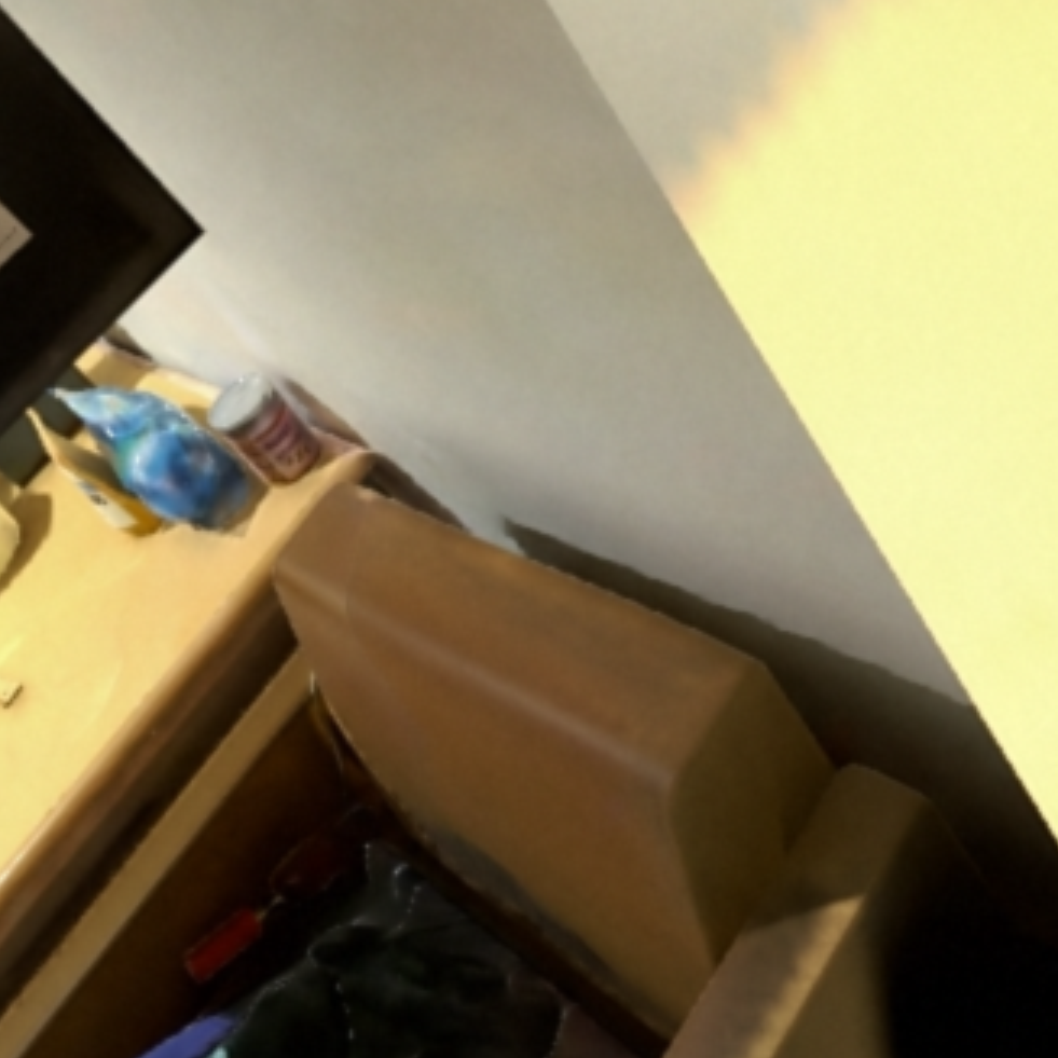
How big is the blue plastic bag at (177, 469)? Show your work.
True size ≈ 23.8 cm
Endpoints: (95, 388), (228, 520)
Size in the image = √((228 − 95)² + (520 − 388)²) = 187 px
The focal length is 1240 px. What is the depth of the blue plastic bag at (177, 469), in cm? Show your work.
Depth = focal length × true size / size in the image = 1240 × 23.8 / 187 = 157.8 cm
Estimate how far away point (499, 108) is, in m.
0.668
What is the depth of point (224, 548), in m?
1.477
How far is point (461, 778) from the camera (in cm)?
113.9
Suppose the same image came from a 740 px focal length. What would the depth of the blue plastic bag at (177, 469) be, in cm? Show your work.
Depth = focal length × true size / size in the image = 740 × 23.8 / 187 = 94.2 cm
